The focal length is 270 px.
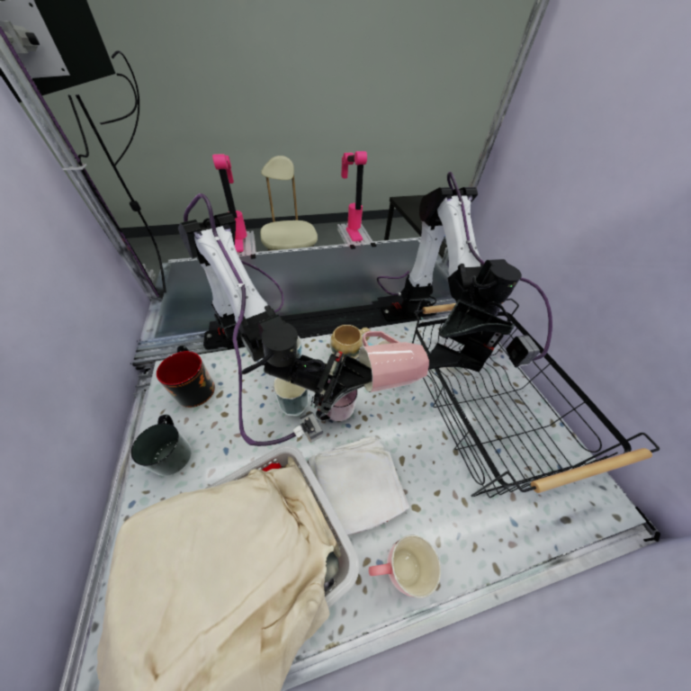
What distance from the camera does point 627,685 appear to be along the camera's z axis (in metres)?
0.205

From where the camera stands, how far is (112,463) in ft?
2.167

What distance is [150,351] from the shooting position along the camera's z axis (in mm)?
855

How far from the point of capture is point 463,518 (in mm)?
592

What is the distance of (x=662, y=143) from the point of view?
1.702 ft

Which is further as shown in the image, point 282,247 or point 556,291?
point 282,247

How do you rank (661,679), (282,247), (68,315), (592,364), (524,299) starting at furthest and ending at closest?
(282,247) > (524,299) > (592,364) > (68,315) > (661,679)

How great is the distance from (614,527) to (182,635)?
0.834 m

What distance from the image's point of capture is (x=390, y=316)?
3.239 ft

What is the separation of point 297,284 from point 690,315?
3.396 ft

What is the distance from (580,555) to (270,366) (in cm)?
74.7

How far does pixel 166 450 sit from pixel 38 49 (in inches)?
37.25

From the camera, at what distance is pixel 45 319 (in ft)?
1.811

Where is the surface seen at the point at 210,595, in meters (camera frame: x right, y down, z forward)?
(-0.195, 0.363, 0.399)

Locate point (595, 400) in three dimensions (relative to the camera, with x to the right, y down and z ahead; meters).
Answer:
(0.638, 0.141, 0.701)

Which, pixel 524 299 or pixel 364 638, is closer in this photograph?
pixel 364 638

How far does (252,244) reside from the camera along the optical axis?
129.4cm

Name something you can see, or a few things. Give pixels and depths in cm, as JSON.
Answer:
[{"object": "beige cloth", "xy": [252, 568], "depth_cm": 42.7}, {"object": "dark patterned cup", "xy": [184, 382], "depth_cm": 65.5}, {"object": "coral pink cup", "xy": [412, 575], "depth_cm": 51.6}, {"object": "chair", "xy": [273, 241], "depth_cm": 195.2}, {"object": "black wire dish rack", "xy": [630, 458], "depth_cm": 49.1}, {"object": "dark green cup", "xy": [152, 448], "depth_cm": 63.0}]
